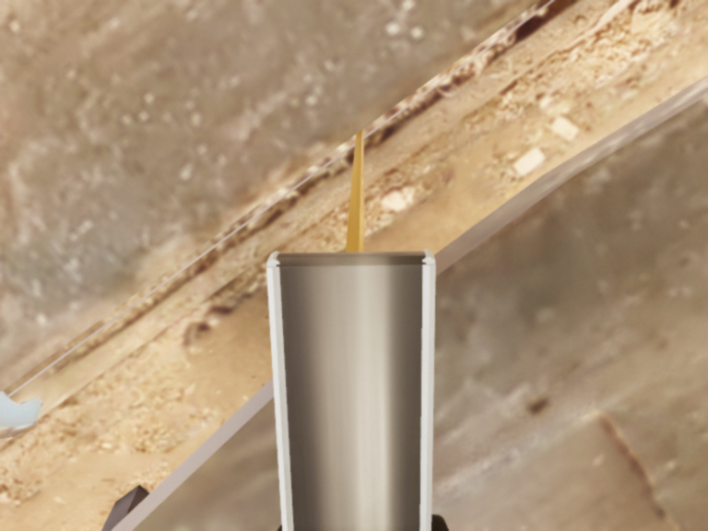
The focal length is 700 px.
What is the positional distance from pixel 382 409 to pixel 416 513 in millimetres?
11

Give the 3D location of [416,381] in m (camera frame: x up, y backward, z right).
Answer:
(-0.010, -0.060, 0.005)

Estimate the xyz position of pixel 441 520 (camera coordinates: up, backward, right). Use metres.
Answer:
(-0.034, -0.095, 0.012)

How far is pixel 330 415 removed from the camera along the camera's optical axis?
61 millimetres

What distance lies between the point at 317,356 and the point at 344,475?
0.012 meters

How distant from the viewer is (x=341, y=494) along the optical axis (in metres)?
0.064

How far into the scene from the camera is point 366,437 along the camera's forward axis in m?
0.062

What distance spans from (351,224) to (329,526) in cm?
2.9

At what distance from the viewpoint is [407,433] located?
0.062 m

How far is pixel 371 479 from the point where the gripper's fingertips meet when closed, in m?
0.042

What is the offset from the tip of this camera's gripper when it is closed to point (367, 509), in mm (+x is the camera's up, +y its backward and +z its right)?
(17, 36, 0)

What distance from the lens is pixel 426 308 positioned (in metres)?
0.058

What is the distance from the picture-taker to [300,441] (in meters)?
0.062

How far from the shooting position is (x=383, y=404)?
6.1cm

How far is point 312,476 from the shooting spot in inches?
2.49

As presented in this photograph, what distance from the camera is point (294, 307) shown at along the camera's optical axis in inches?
2.29

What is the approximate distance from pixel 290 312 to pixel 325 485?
0.67 inches

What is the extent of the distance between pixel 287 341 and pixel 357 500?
0.055 feet

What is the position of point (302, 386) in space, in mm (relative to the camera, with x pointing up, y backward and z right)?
(-10, -60, -4)
